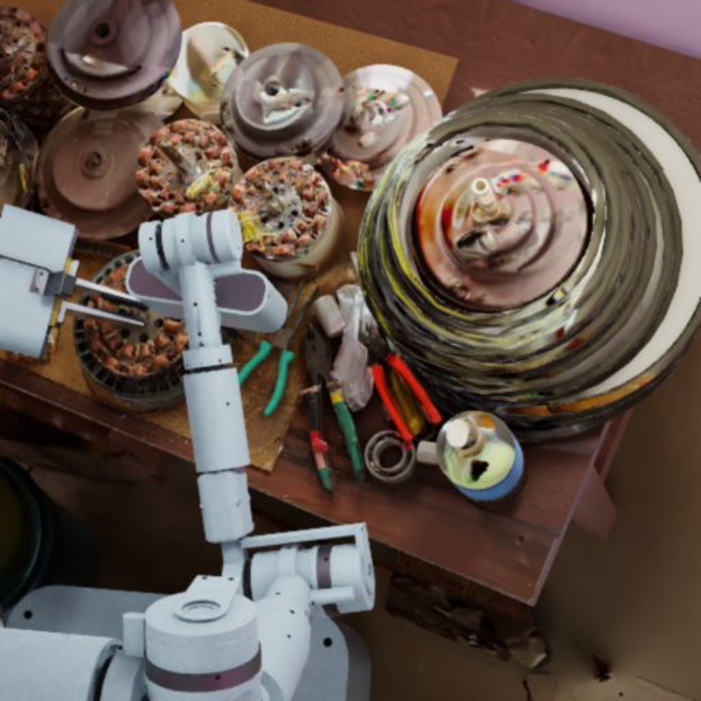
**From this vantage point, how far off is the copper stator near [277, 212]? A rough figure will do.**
roughly 7 ft

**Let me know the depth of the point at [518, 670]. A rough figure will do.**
roughly 9 ft

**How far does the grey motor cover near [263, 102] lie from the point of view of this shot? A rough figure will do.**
roughly 7 ft

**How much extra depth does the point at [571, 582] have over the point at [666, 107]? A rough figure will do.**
roughly 2 ft

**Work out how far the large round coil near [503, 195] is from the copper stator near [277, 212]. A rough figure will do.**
roughly 1 ft

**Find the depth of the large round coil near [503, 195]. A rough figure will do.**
roughly 6 ft

